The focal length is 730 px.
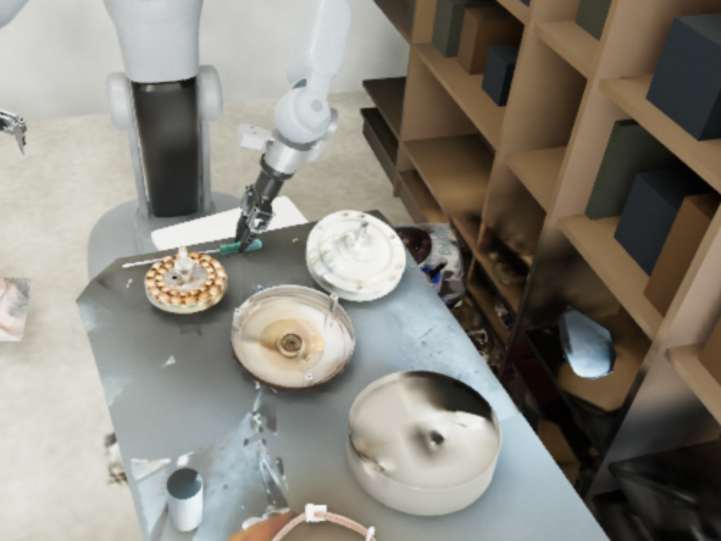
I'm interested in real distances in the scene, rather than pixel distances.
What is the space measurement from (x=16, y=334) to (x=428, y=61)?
151.9cm

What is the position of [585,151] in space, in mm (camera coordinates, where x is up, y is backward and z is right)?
(262, -1663, 495)

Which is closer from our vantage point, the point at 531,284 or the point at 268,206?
the point at 268,206

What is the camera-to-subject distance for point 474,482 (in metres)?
0.998

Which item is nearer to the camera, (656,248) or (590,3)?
(656,248)

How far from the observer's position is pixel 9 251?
2.499m

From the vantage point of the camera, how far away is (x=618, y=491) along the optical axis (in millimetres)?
1793

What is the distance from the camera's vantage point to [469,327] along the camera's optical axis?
234.1cm

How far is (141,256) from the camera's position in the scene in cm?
139.9

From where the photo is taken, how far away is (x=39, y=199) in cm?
274.4

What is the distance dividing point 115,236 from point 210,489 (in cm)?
132.8

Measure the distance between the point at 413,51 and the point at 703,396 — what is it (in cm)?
156.6

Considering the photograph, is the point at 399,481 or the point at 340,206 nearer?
the point at 399,481

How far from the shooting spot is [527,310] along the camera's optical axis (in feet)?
6.443

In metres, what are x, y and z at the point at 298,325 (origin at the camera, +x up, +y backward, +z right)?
(-0.096, -1.259, -0.108)

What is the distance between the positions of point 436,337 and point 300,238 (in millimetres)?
367

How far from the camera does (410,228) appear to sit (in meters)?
2.389

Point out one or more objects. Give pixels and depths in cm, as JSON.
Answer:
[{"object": "round metal container", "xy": [393, 451], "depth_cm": 104.1}, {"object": "round metal cover", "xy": [264, 343], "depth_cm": 122.5}, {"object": "cream fan motor housing", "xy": [359, 272], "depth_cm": 132.0}]
